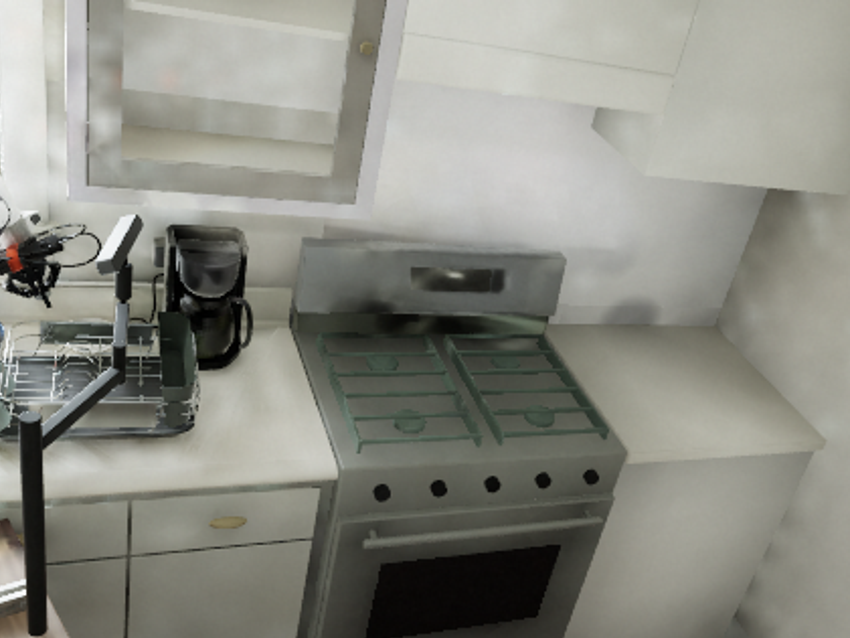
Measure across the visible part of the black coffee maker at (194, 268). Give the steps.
Real size ≈ 18.6 cm
Opposite edges: (164, 267), (246, 270)
Size in pixels = √((246 − 164)² + (270 − 267)²) = 82 px
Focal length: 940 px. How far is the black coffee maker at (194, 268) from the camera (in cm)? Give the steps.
Distance = focal length × real size / size in pixels = 940 × 18.6 / 82 = 213.2 cm
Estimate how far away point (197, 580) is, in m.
2.157
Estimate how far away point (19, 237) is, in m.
2.022
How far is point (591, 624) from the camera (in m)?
2.892
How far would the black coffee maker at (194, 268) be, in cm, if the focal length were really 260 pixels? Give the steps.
Distance = focal length × real size / size in pixels = 260 × 18.6 / 82 = 59.0 cm
